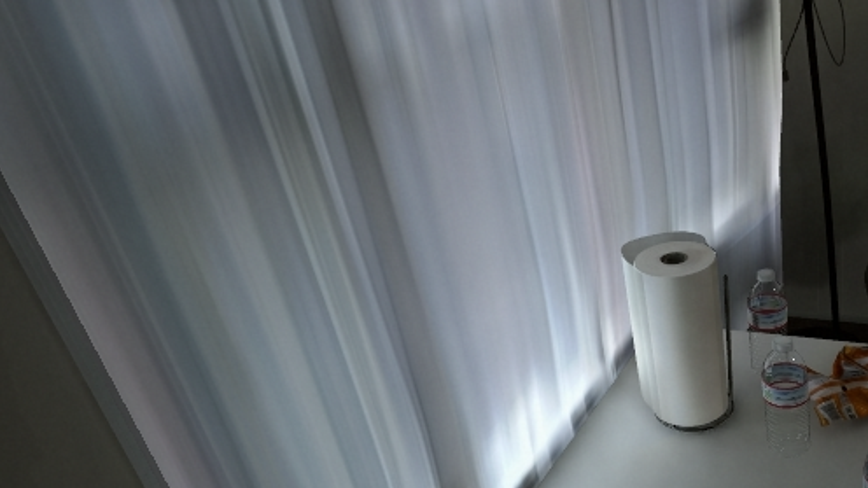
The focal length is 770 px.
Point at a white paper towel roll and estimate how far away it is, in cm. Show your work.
Location: (681, 271)
Opposite edges: (665, 232), (693, 426)
Size in pixels = √((693 − 665)² + (426 − 232)²) = 196 px
Physical size ≈ 31.7 cm
Depth = focal length × physical size / size in pixels = 770 × 31.7 / 196 = 124.5 cm
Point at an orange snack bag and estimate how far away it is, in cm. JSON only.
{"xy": [849, 389], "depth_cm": 121.4}
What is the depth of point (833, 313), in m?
2.548
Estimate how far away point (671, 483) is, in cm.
116.6
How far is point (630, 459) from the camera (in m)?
1.231
